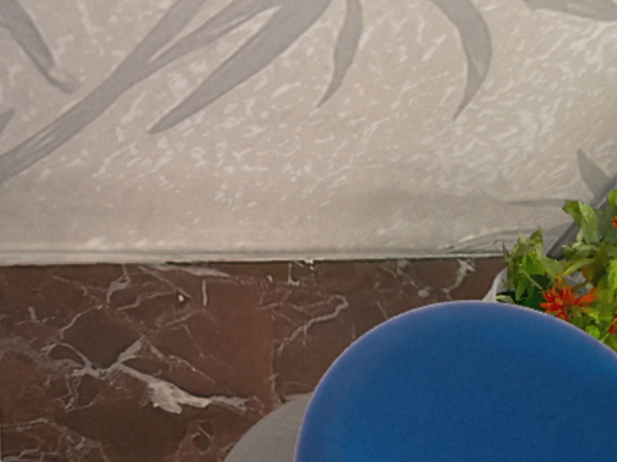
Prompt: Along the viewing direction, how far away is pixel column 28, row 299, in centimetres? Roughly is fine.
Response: 65 cm

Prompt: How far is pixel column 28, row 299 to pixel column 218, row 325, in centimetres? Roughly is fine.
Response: 13 cm

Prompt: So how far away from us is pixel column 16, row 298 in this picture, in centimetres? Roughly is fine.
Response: 64 cm

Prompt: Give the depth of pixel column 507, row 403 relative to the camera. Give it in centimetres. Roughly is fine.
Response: 8 cm

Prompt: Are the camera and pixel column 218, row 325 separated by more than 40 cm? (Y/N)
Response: Y

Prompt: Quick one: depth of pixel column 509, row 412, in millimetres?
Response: 77 mm

